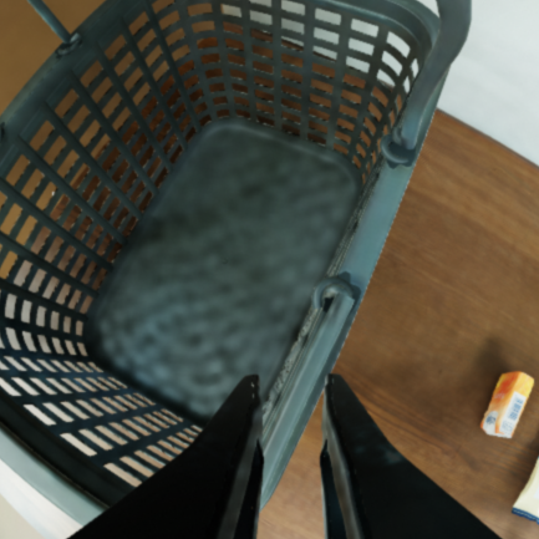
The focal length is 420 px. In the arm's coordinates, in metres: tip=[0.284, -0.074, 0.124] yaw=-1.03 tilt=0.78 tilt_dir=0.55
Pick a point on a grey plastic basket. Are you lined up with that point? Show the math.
Grey plastic basket: at (212, 299)
Spot straight below the gripper: (296, 395)
Offset right in the picture ≈ -0.097 m
Offset up in the picture ≈ 0.106 m
Picture right, in the arm's axes = (cos(yaw), sin(yaw)) = (cos(-1.03), sin(-1.03)) = (0.515, -0.857)
Picture up, in the arm's axes = (-sin(yaw), cos(yaw)) = (0.857, 0.515)
Move = offset right × picture right + offset up × picture up = -0.097 × (0.515, -0.857) + 0.106 × (0.857, 0.515) = (0.041, 0.138) m
Target = tip + move = (0.284, -0.074) + (0.041, 0.138) = (0.325, 0.064) m
Length of the move = √(0.041² + 0.138²) = 0.144 m
Lined up (within 0.02 m)? 0.144 ≥ 0.02, so no
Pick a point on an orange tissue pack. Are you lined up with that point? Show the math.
Orange tissue pack: at (506, 407)
Spot straight below the gripper: (296, 395)
Offset right in the picture ≈ 0.223 m
Offset up in the picture ≈ -0.028 m
Picture right, in the arm's axes = (cos(yaw), sin(yaw)) = (cos(-1.03), sin(-1.03)) = (0.515, -0.857)
Picture up, in the arm's axes = (-sin(yaw), cos(yaw)) = (0.857, 0.515)
Move = offset right × picture right + offset up × picture up = 0.223 × (0.515, -0.857) + (-0.028) × (0.857, 0.515) = (0.091, -0.206) m
Target = tip + move = (0.284, -0.074) + (0.091, -0.206) = (0.375, -0.280) m
Length of the move = √(0.091² + (-0.206)²) = 0.225 m
Lined up (within 0.02 m)? 0.225 ≥ 0.02, so no
